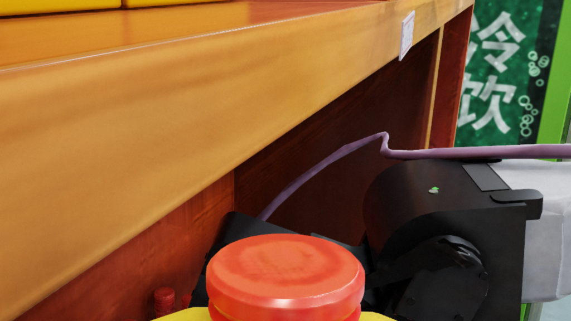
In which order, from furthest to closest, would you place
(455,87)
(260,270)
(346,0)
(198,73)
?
(455,87) > (346,0) > (198,73) > (260,270)

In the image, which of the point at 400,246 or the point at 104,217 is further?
the point at 400,246

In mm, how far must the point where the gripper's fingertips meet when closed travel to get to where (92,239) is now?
38

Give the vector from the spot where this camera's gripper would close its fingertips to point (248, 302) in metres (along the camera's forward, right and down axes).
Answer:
(-0.026, -0.004, -0.012)

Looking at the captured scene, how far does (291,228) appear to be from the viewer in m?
0.762

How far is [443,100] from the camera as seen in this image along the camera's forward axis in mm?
1261

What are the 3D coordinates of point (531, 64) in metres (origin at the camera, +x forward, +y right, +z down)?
(1.704, 0.779, -0.303)

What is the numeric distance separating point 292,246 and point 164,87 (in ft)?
0.162

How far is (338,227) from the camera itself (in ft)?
2.408

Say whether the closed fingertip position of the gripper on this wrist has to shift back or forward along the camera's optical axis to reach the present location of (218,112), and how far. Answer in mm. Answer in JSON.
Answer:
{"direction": "forward", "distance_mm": 44}

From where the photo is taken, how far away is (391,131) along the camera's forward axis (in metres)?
0.666

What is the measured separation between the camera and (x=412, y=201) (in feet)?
0.794

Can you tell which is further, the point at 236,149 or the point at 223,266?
the point at 236,149

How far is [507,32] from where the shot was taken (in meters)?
1.702

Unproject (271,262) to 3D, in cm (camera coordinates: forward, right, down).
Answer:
(7.6, -0.2, 1.4)

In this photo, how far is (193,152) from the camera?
12.7 centimetres

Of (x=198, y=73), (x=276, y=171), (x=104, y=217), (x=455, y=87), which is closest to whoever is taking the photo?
(x=104, y=217)

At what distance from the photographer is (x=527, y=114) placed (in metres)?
1.752

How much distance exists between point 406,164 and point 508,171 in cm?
5.0

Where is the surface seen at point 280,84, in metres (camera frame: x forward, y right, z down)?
(0.174, -0.002, -0.024)

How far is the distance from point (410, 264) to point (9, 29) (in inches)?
6.57

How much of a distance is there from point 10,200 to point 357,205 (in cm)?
65.1

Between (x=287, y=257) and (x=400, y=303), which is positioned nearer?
(x=287, y=257)

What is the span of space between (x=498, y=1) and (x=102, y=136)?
5.924ft

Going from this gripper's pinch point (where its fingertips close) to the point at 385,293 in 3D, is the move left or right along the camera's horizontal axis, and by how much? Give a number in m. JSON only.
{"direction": "right", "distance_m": 0.045}

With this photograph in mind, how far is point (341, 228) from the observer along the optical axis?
732 millimetres

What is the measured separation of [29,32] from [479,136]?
185.7cm
